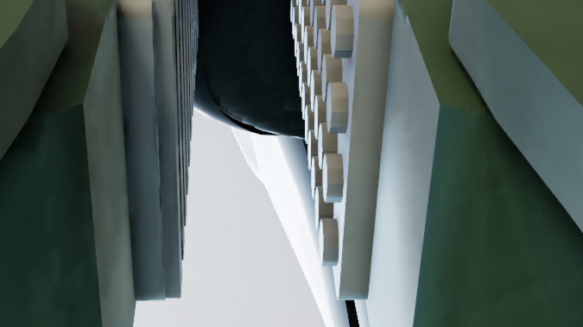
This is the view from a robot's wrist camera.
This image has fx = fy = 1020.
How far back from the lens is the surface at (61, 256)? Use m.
About 0.047 meters.
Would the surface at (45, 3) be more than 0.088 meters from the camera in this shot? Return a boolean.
False
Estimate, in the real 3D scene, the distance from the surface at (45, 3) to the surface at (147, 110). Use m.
About 0.017 meters.
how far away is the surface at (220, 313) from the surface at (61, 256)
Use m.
About 0.295 meters.
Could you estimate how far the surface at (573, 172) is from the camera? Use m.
About 0.036 meters.
